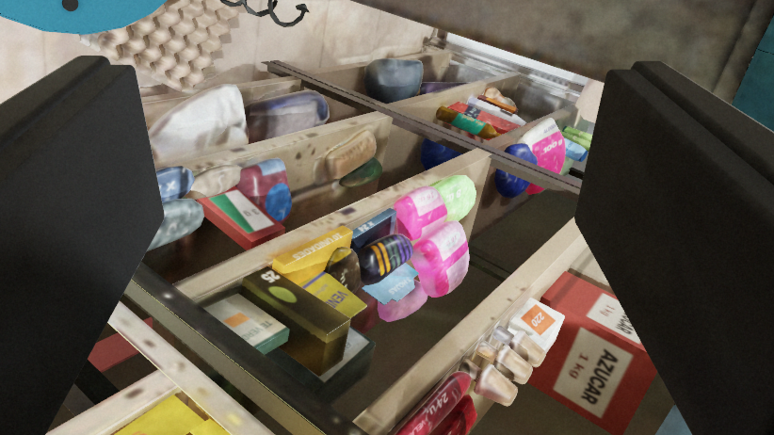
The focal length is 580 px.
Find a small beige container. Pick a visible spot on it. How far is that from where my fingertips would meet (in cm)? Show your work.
Where the fingertips would meet: pixel (371, 146), depth ≈ 7.6 cm
Small beige container: pixel (485, 385), depth ≈ 74.3 cm
Forward = object depth − fingertip depth = 74.3 − 7.6 = 66.7 cm
Right of the fingertips ≈ 14.3 cm
Down from the fingertips ≈ 25.8 cm
Distance = √(forward² + right² + down²) = √(66.7² + 14.3² + 25.8²) = 72.9 cm
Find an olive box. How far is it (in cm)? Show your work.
Location: (304, 314)
Opposite edges: (242, 280), (343, 354)
Apparent size = √((343 − 242)² + (354 − 280)²) = 125 px
Real size ≈ 17.9 cm
Depth = focal length × real size / apparent size = 580 × 17.9 / 125 = 83.1 cm
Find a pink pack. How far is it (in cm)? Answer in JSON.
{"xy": [430, 259], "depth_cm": 110.9}
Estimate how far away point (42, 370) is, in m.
0.050
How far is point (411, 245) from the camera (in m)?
1.073
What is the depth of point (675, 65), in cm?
45.4
